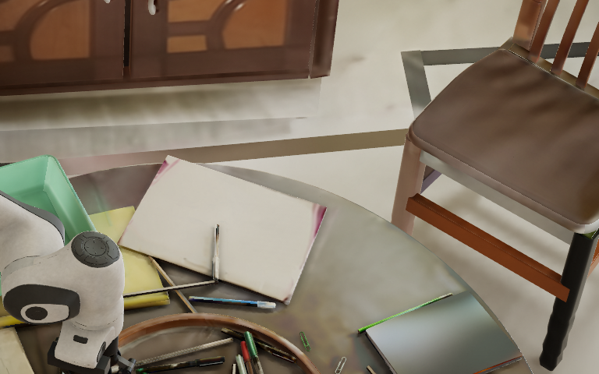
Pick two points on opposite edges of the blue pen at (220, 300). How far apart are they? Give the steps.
True size: about 11.5 cm
Edges: (188, 298), (257, 304)
Size in the image = sqrt((257 - 188)^2 + (304 - 298)^2) = 69 px
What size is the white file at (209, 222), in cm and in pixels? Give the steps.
True size: about 30.6 cm
Edges: (141, 199), (308, 256)
Size in the image = sqrt((308 - 141)^2 + (256 - 199)^2) = 176 px
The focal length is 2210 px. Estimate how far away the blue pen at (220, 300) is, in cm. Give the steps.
Depth = focal length * true size / size in the image = 2210 * 11.5 / 69 = 368.3 cm
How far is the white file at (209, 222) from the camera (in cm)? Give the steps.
Depth = focal length * true size / size in the image = 2210 * 30.6 / 176 = 384.2 cm
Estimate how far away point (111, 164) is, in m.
4.86
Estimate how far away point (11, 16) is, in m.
4.58
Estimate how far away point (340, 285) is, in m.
3.74
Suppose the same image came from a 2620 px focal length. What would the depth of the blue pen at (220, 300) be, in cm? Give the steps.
Depth = focal length * true size / size in the image = 2620 * 11.5 / 69 = 436.7 cm
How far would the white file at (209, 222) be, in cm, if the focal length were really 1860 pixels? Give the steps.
Depth = focal length * true size / size in the image = 1860 * 30.6 / 176 = 323.4 cm
